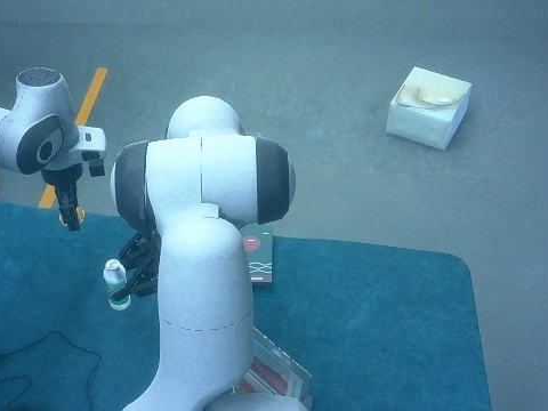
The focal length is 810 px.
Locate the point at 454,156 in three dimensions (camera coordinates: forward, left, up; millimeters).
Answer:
(3013, -675, 181)

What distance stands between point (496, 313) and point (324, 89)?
1.23 m

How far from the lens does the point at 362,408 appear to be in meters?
1.44

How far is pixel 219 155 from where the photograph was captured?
926 mm

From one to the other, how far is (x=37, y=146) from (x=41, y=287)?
0.43 meters

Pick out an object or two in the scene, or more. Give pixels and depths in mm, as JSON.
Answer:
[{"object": "white case", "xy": [429, 98], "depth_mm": 3027}]

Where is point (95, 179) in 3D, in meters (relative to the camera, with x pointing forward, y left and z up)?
(2.914, 0.646, 0.093)

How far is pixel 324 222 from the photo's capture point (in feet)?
9.11

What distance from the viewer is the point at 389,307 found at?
5.233 feet

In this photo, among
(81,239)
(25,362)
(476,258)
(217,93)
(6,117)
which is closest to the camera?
(6,117)

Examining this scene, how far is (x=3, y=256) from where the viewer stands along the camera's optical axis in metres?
1.68

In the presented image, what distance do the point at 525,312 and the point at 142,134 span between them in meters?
1.54

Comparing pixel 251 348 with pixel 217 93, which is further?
pixel 217 93

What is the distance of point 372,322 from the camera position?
5.149 ft

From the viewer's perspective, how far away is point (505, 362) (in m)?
2.38

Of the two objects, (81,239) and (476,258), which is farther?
(476,258)

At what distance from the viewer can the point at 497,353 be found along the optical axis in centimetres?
240.5

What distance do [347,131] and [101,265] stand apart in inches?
64.26
